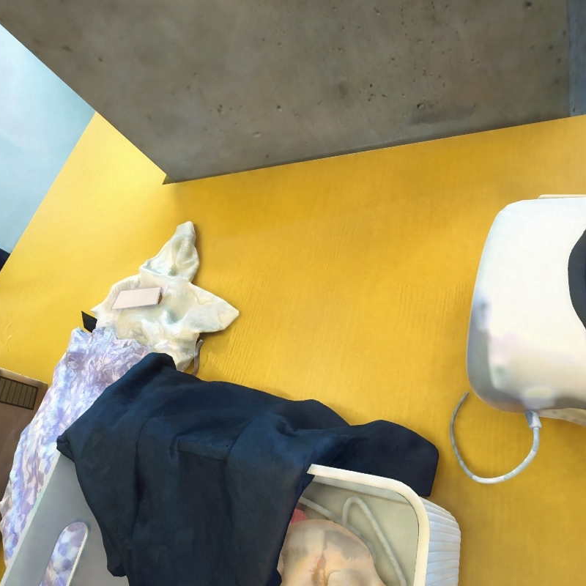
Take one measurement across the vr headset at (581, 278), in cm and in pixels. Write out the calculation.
True span ≈ 17.3 cm
Edges: (579, 424), (583, 195)
Apparent span = sqrt((583 - 579)^2 + (424 - 195)^2) = 229 px
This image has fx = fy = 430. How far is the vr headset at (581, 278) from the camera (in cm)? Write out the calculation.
Depth = focal length * true span / apparent span = 430 * 17.3 / 229 = 32.5 cm
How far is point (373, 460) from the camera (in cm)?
38.9
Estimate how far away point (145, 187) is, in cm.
93.4
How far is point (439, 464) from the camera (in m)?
0.43
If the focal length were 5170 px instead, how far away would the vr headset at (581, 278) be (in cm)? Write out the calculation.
Depth = focal length * true span / apparent span = 5170 * 17.3 / 229 = 390.6 cm
